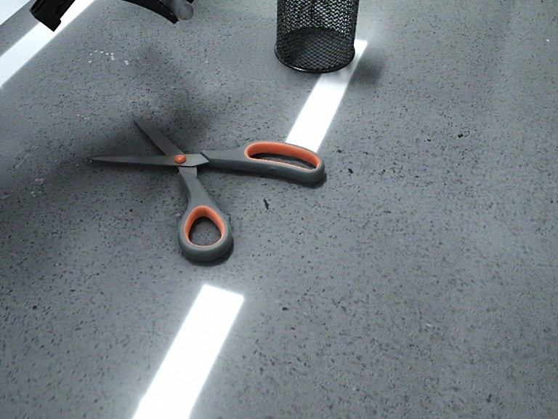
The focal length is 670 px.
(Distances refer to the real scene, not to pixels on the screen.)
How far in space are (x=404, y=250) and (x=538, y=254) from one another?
101 millimetres

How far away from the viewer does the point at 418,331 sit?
1.489 ft

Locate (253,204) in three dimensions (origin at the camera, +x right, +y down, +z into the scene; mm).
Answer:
(-21, -4, 533)

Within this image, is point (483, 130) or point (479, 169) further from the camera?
point (483, 130)

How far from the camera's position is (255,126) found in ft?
1.972

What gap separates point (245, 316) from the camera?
1.506 feet

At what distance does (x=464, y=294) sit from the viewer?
47.6cm

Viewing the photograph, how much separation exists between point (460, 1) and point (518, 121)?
0.217 meters

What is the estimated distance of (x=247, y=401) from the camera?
415mm

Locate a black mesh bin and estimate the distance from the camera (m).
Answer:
(295, 52), 0.678 m

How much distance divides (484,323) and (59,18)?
0.389 m

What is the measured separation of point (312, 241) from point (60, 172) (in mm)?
219

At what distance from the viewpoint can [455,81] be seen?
0.656 m

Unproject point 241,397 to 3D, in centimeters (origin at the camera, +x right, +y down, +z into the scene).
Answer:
(-2.3, 11.7, 41.7)

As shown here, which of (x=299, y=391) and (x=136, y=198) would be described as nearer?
(x=299, y=391)

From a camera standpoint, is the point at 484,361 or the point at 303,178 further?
the point at 303,178

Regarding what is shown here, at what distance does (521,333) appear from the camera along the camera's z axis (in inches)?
17.89

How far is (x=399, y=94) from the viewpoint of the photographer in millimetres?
639
